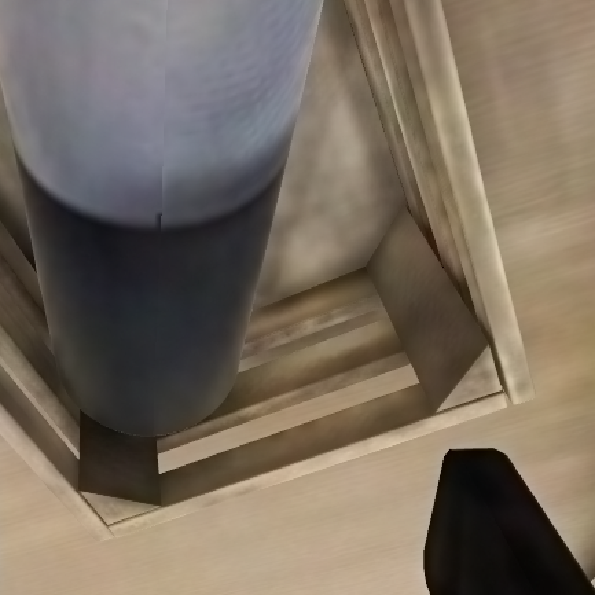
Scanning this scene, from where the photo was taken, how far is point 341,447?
0.18m

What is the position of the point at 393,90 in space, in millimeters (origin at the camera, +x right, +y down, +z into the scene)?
(18, -42, 166)

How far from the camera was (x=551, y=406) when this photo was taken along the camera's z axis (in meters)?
0.28

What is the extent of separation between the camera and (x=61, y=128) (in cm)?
10.5

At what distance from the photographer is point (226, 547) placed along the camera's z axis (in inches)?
11.75

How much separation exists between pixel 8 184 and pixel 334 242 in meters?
0.09

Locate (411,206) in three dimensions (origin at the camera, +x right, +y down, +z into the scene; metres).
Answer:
(0.028, -0.023, 0.215)

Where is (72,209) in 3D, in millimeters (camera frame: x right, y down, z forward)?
(-35, -14, 119)

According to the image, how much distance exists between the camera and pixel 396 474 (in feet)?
0.95

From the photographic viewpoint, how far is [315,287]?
0.23m

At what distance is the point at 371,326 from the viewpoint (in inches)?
8.21

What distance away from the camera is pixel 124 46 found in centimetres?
9.1

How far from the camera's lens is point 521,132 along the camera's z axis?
0.21 m
